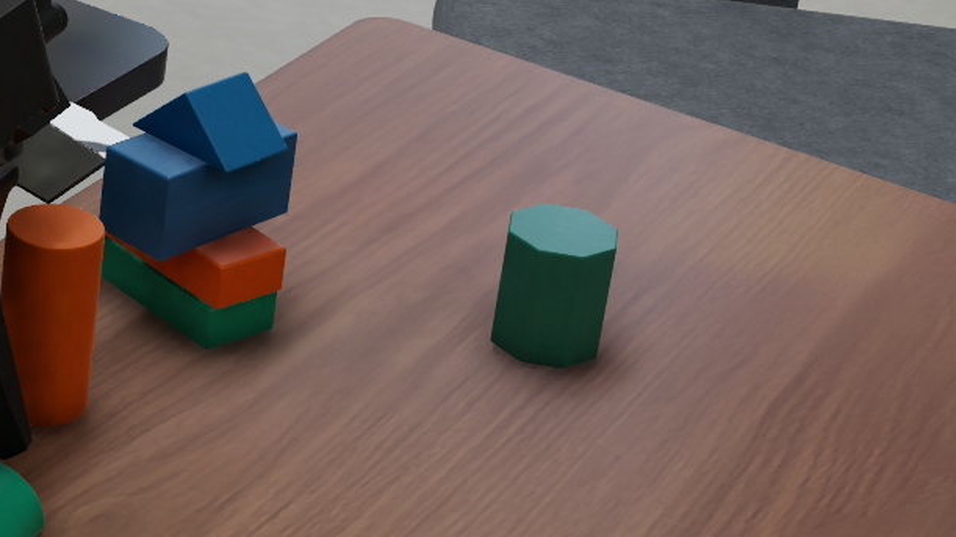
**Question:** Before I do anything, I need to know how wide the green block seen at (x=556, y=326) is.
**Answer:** approximately 0.035 m

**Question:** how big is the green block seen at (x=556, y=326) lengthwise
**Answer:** approximately 0.052 m

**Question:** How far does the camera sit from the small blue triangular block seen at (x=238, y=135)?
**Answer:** approximately 0.937 m

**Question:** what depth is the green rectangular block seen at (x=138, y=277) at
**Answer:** approximately 0.968 m

